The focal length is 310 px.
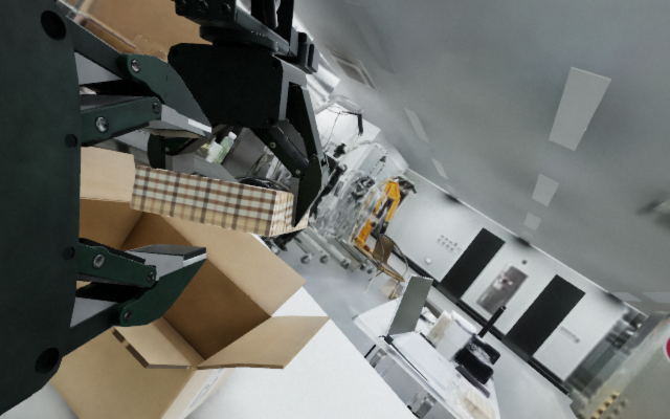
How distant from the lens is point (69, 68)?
0.216ft

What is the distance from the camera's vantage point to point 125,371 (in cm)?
23.6

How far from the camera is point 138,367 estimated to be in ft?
0.767

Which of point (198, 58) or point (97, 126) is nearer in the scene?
point (97, 126)

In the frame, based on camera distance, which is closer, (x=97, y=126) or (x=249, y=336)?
(x=97, y=126)

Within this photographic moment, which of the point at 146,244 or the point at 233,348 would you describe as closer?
the point at 233,348

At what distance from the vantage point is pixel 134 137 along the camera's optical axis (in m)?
1.114

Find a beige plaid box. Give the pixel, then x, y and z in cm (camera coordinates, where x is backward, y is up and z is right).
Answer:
(149, 194), at (-20.6, 1.0, -12.3)

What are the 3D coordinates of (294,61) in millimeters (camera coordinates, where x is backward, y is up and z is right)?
(-293, 139, -38)

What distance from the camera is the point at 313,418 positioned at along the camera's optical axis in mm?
407

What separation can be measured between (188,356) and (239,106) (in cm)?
30.0

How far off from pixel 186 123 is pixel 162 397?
0.207m

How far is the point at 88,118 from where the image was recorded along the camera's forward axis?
86mm

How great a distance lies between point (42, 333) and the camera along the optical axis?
2.52 inches

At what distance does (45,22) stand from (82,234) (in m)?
0.364

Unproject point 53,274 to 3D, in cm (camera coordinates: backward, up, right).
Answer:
(-6.6, -1.4, -5.9)

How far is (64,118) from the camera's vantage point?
0.065 meters

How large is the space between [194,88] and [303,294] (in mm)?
592
